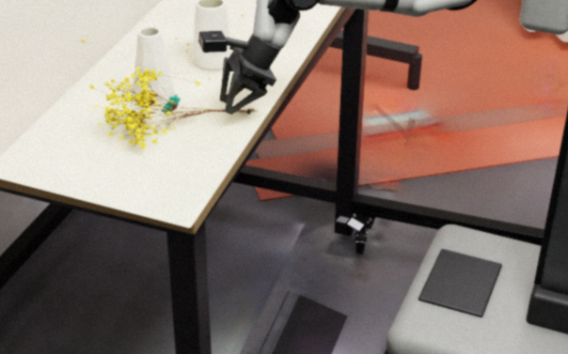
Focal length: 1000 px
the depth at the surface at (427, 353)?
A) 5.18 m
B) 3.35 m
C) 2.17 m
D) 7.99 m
C
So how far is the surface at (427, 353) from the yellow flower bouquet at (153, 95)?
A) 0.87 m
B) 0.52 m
A
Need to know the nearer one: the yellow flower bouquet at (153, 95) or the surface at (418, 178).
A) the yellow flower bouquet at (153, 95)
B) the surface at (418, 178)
A
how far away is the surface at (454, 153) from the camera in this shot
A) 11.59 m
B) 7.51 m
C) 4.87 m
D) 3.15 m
D
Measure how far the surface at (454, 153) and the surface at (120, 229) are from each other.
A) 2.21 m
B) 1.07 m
B
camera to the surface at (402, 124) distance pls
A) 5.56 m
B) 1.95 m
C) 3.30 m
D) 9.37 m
C
